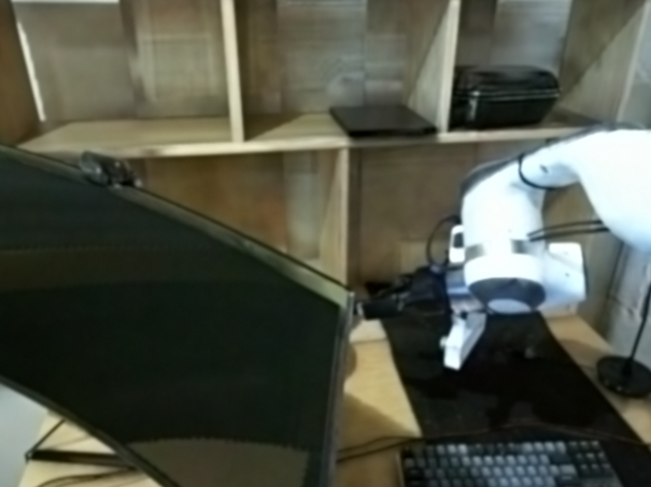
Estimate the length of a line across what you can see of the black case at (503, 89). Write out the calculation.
Physical span: about 13.4 cm
Edges: (503, 64), (505, 127)
Apparent span = sqrt((505 - 503)^2 + (127 - 64)^2) = 63 px
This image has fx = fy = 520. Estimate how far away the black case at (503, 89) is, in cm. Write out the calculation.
Distance = focal length * physical span / apparent span = 520 * 13.4 / 63 = 110.6 cm
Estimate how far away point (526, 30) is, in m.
1.264
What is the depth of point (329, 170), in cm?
111.2
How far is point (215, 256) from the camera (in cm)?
52.8
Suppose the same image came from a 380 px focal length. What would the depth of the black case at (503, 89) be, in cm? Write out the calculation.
Distance = focal length * physical span / apparent span = 380 * 13.4 / 63 = 80.8 cm
